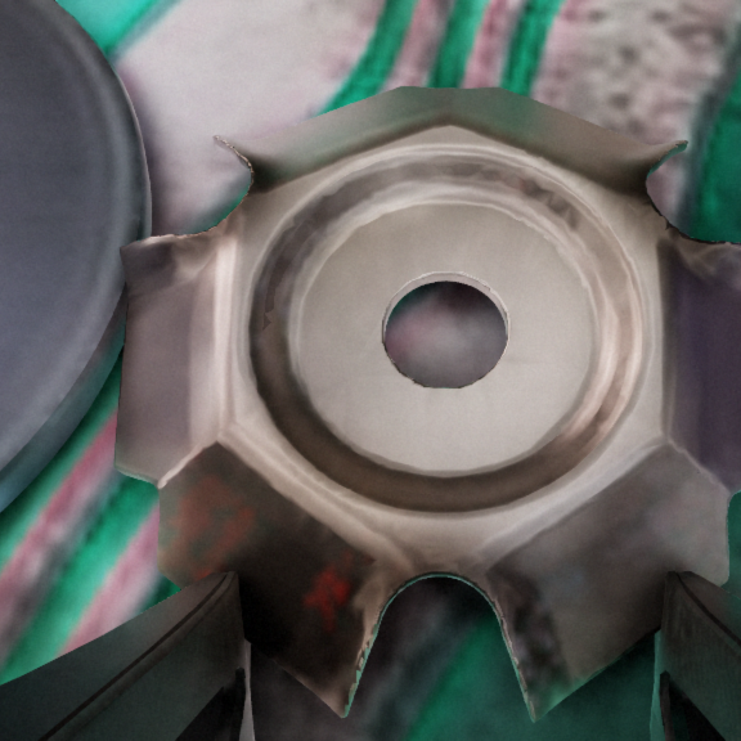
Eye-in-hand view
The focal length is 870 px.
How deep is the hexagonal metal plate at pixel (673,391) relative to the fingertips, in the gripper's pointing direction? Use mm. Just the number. 7
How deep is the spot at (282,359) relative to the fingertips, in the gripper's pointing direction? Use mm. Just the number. 12
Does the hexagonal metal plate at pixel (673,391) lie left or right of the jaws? right
